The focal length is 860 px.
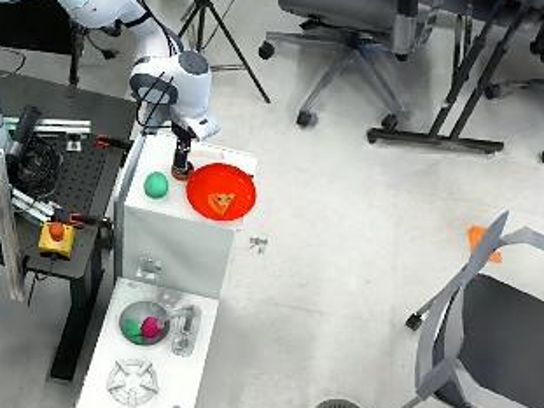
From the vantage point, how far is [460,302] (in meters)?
2.231

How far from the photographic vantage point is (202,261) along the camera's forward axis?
235.6cm

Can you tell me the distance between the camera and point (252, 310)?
3010 millimetres

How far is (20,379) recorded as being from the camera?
2.737 m

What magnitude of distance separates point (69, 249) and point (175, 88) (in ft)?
1.679

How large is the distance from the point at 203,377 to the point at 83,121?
0.956m

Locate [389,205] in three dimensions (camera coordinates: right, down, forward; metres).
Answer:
(0.459, 0.008, 3.367)

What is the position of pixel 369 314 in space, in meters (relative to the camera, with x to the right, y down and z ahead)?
(0.354, 0.397, 3.078)

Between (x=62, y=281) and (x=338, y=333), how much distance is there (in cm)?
97.2

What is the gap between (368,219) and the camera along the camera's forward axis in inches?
130.43

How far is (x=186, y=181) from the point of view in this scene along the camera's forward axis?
2268mm

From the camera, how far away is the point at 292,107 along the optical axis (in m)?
3.567

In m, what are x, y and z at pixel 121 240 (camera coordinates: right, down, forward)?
(-0.419, 0.104, 2.422)

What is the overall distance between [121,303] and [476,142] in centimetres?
174.4

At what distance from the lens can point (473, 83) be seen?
3.821 meters

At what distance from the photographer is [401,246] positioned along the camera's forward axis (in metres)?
3.269
